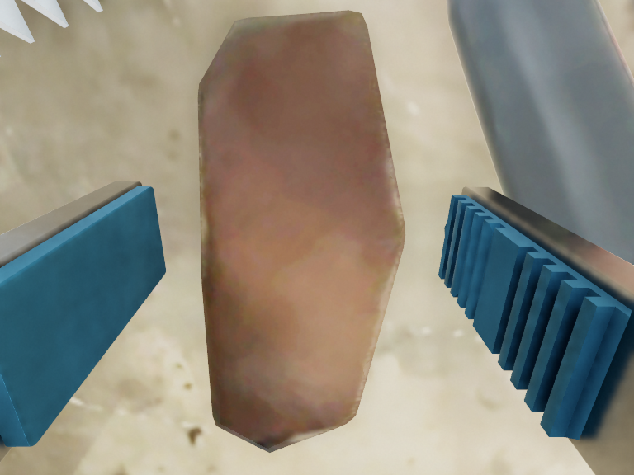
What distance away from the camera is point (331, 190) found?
9.3 cm

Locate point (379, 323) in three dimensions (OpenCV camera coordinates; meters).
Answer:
(0.017, 0.023, 0.098)

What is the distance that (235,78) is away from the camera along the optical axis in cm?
9.0

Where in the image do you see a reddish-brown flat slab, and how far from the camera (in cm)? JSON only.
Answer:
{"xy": [267, 146], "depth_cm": 9.2}

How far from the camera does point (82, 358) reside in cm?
5.5

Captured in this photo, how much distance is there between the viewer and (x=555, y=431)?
47mm

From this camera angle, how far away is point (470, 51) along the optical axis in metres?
0.080

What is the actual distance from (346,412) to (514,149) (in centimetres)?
7.8

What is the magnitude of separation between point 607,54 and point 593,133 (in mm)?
15

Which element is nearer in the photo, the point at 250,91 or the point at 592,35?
the point at 592,35

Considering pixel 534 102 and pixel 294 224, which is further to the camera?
pixel 294 224

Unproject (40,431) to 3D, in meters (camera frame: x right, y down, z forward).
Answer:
(-0.035, 0.025, 0.046)

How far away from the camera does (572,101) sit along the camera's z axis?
0.070 meters

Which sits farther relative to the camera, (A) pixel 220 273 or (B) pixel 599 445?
(A) pixel 220 273

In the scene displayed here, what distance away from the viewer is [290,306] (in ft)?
0.318

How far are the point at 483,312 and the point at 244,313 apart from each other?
5.9 centimetres

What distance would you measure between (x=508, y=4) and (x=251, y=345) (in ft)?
0.317

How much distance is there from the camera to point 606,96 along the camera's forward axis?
69 millimetres
